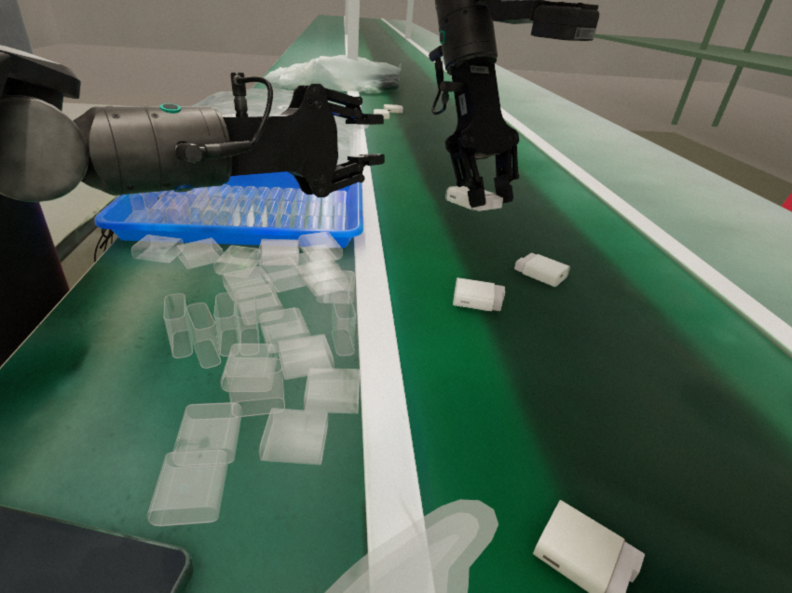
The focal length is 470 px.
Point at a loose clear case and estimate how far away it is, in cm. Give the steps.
Position in the image: (202, 422)
Edges: (181, 422), (238, 434)
Span in the image = √((238 − 181)² + (434 − 422)²) = 58 px
True span ≈ 4.2 cm
Distance = focal length × true span / span in the image = 470 × 4.2 / 58 = 34.0 cm
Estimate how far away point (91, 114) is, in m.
0.297
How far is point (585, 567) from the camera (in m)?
0.273
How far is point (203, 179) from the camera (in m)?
0.338
